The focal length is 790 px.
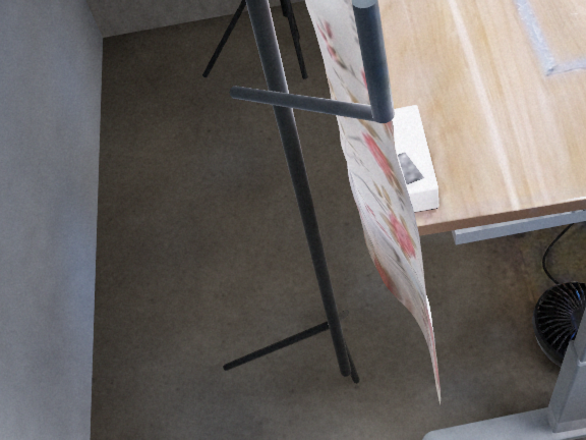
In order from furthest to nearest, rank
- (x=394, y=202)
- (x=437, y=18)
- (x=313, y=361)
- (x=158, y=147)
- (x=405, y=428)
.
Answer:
(x=158, y=147) → (x=313, y=361) → (x=405, y=428) → (x=437, y=18) → (x=394, y=202)

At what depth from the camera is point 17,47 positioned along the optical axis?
5.965 ft

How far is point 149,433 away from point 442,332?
712mm

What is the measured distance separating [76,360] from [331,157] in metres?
0.851

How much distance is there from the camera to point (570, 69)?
1.090 m

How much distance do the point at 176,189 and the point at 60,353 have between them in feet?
2.020

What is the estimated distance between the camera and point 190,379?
1.866m

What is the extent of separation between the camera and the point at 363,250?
6.533 feet

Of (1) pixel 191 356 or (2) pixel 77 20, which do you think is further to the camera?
(2) pixel 77 20

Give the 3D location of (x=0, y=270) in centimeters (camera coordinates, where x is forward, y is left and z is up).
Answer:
(151.7, 55.8, -9.6)

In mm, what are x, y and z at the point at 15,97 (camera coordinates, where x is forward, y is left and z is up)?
(1751, 610, 270)

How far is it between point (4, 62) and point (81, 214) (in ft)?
1.544

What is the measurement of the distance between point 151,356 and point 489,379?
0.799 metres

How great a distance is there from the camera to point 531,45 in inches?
44.34

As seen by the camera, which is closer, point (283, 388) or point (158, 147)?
point (283, 388)

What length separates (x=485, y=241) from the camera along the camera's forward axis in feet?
6.401

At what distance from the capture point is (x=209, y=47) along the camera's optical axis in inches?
97.94

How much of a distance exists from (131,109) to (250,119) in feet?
1.237

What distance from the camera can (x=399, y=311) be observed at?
1.882 metres

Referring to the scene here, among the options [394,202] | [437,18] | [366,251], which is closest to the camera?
[394,202]

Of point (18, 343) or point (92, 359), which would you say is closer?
point (18, 343)

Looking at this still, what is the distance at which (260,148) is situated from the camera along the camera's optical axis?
222.7 centimetres

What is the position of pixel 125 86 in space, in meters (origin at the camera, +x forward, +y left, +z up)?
(2.447, 0.516, 0.413)
